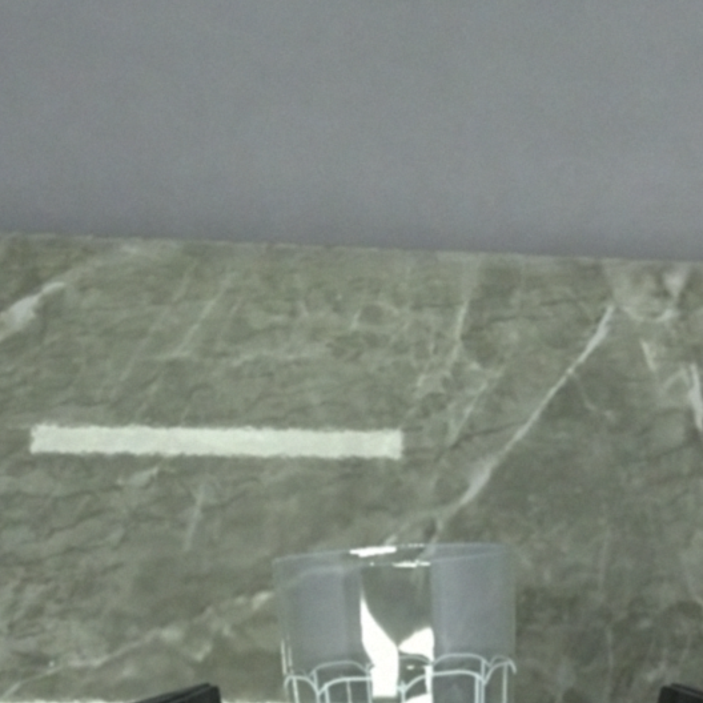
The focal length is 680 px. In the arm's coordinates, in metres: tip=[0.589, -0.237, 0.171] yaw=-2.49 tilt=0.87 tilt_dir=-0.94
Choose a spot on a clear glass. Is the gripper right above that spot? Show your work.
Clear glass: at (441, 611)
Spot straight below the gripper: (419, 684)
Offset right in the picture: about 0.006 m
Offset up in the picture: about 0.019 m
Picture right, in the arm's axes = (cos(yaw), sin(yaw)) = (cos(-2.49), sin(-2.49)) = (-0.795, -0.606)
Picture up, in the arm's axes = (-sin(yaw), cos(yaw)) = (0.606, -0.795)
Move = offset right * picture right + offset up * picture up = 0.006 * (-0.795, -0.606) + 0.019 * (0.606, -0.795) = (0.007, -0.019) m
New position = tip + move = (0.589, -0.237) + (0.007, -0.019) = (0.596, -0.256) m
Distance to move = sqrt(0.007^2 + (-0.019)^2) = 0.02025 m
Lined up (within 0.02 m)? 0.02025 >= 0.02, so no
